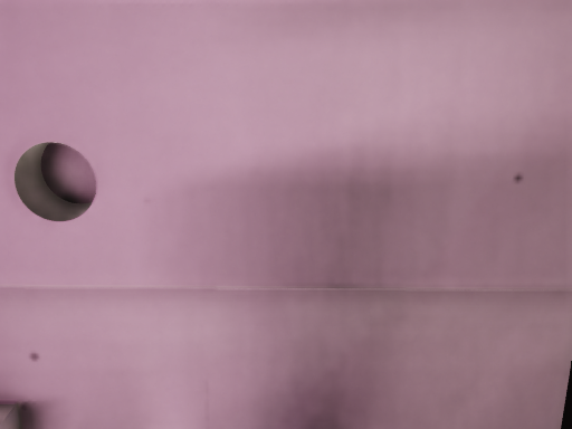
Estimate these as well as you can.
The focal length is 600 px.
In this picture, how far from the camera is the spot at (170, 380) (inches)? Reply in plain English. Somewhere near 6.1 inches.
Which is more close to camera, the spot at (124, 24) or the spot at (480, 408)? Reply in plain English. The spot at (124, 24) is closer.
Taking depth into account, what's the distance between the spot at (34, 417) and the spot at (124, 24) (inches)? Reply in plain English. Approximately 4.1 inches.
which is deeper the spot at (561, 190) or the spot at (506, 406)
Reply in plain English. It would be the spot at (506, 406).
Could you estimate how far the spot at (34, 417) is from the camera (inches)? Reply in plain English. The spot at (34, 417) sits about 6.2 inches away.
